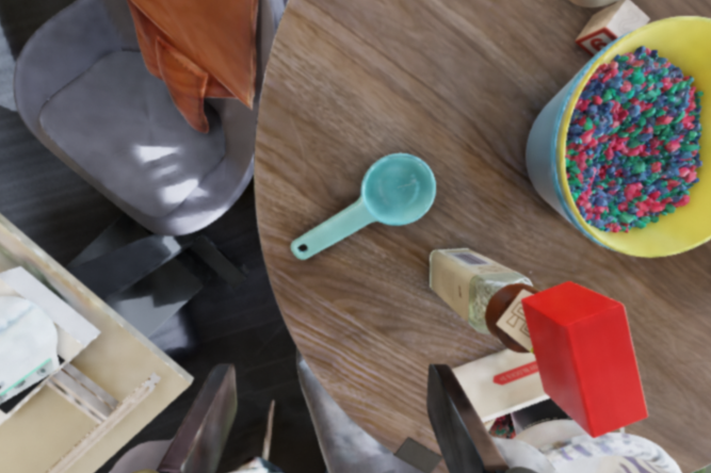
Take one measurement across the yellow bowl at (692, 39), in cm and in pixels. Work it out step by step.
Real size ≈ 17.3 cm
Edge pixels: (646, 24), (646, 256)
Size in the image = 256 - 24 = 232 px
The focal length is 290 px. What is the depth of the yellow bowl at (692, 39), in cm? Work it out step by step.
Distance = focal length · real size / size in the image = 290 · 17.3 / 232 = 21.6 cm
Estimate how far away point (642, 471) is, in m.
0.24
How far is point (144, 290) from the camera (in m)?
1.10
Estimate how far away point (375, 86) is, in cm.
26.5
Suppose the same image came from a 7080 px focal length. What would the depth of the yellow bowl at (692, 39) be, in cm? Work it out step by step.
Distance = focal length · real size / size in the image = 7080 · 17.3 / 232 = 527.9 cm
